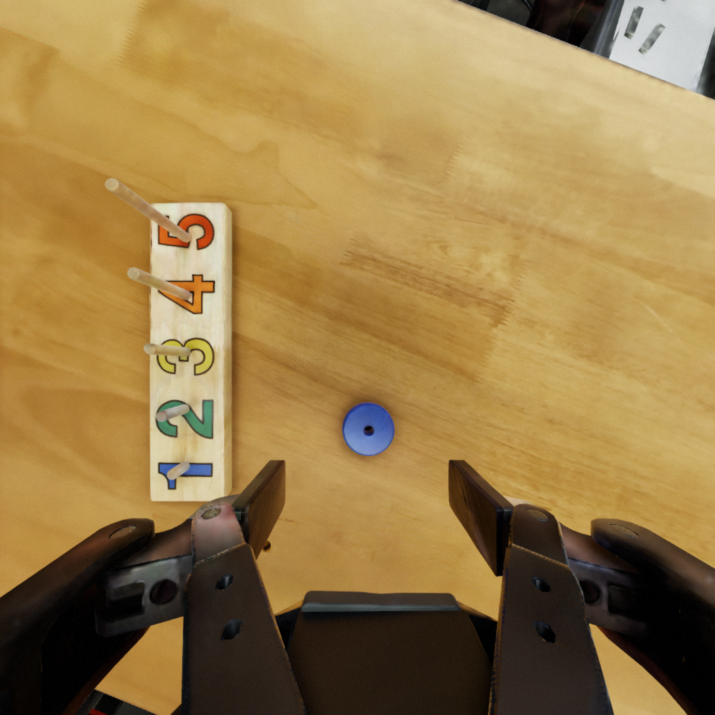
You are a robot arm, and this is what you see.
Identify whether the wooden holder located at column 200, row 365 is left or right of the gripper in the image.
Answer: Left.
What distance is point column 21, row 238 from the robot's fingertips?
Answer: ~31.1 centimetres.
Closer to the TCP: point column 584, row 244 or point column 174, row 351?
Answer: Point column 174, row 351.
How far forward is the wooden holder located at column 200, row 365, measured from the fingertips along where the gripper points?
Answer: ~4.8 centimetres.
